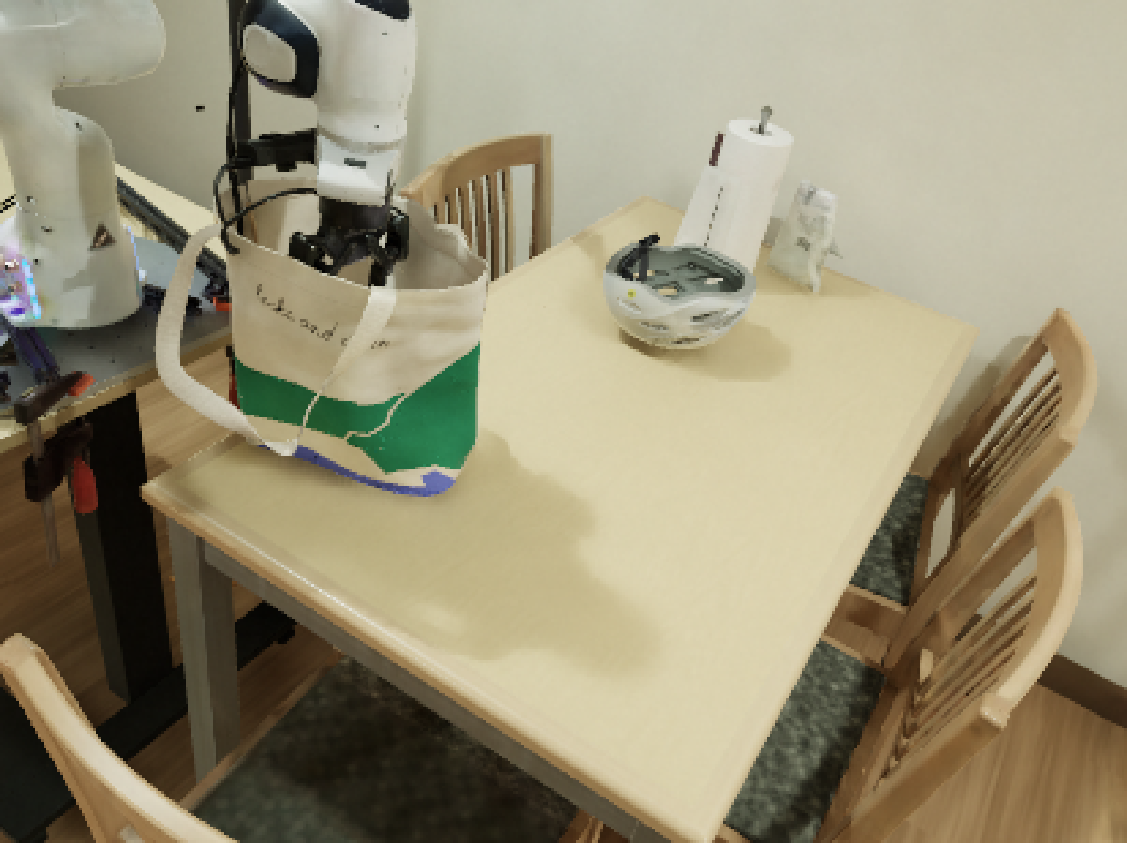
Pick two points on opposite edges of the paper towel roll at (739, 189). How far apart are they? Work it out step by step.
Real size ≈ 13.9 cm
Opposite edges: (701, 176), (774, 202)
Apparent size = sqrt((774 - 701)^2 + (202 - 176)^2) = 77 px
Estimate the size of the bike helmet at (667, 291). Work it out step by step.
Real size ≈ 23.6 cm
Opposite edges: (603, 270), (741, 316)
Apparent size = sqrt((741 - 603)^2 + (316 - 270)^2) = 145 px
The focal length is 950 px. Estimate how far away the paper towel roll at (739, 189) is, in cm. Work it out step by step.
Distance = focal length * real size / apparent size = 950 * 13.9 / 77 = 171.5 cm
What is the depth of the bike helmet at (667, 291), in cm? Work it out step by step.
Distance = focal length * real size / apparent size = 950 * 23.6 / 145 = 154.6 cm
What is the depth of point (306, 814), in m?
1.181
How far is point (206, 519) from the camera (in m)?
1.106
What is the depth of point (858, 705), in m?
1.469
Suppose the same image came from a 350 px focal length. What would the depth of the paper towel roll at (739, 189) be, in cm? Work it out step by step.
Distance = focal length * real size / apparent size = 350 * 13.9 / 77 = 63.2 cm
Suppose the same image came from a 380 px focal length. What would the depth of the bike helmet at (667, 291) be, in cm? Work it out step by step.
Distance = focal length * real size / apparent size = 380 * 23.6 / 145 = 61.8 cm
